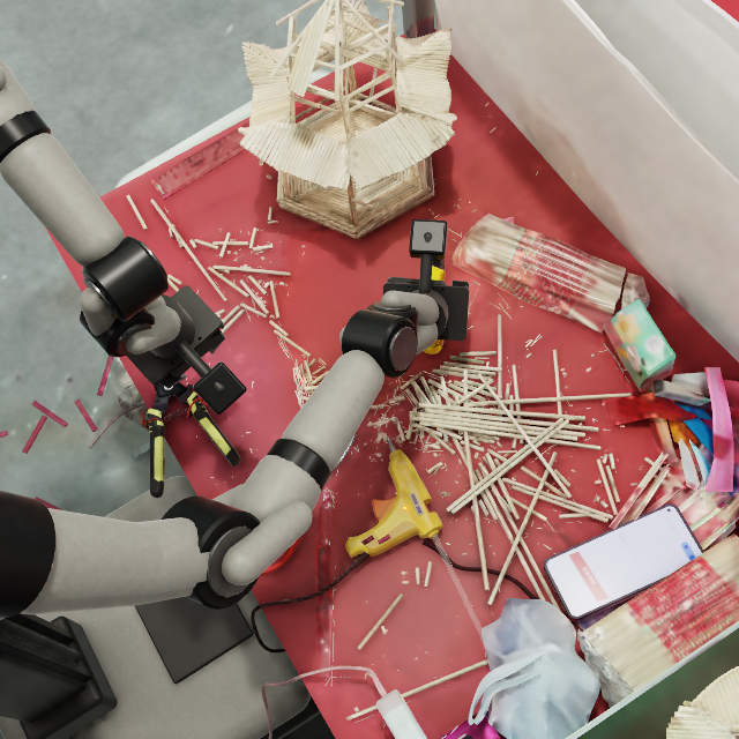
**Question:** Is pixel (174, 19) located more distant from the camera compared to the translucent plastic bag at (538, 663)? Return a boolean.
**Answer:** true

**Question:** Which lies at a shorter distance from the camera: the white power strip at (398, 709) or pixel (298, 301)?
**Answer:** the white power strip at (398, 709)

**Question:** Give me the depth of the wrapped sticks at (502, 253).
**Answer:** ~1.25 m

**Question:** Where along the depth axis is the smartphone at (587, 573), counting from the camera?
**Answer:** ~1.09 m

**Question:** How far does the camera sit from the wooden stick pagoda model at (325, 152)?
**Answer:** ~1.19 m

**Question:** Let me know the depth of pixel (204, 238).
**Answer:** ~1.34 m

